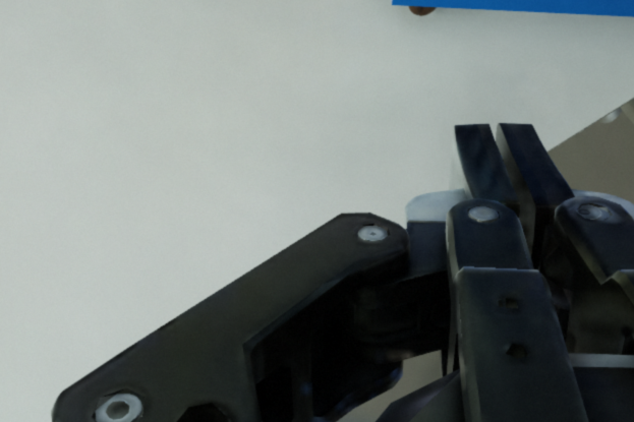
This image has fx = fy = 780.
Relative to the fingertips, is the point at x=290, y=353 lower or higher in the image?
The point at x=290, y=353 is lower in the image.
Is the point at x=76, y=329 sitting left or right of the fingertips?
My answer: left.
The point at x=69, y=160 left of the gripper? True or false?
True
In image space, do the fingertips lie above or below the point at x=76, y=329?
In the camera image, the fingertips are above the point at x=76, y=329.
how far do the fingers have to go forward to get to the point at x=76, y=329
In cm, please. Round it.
About 5 centimetres along the axis.
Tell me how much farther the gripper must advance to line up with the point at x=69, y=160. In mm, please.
54 millimetres in the pointing direction.
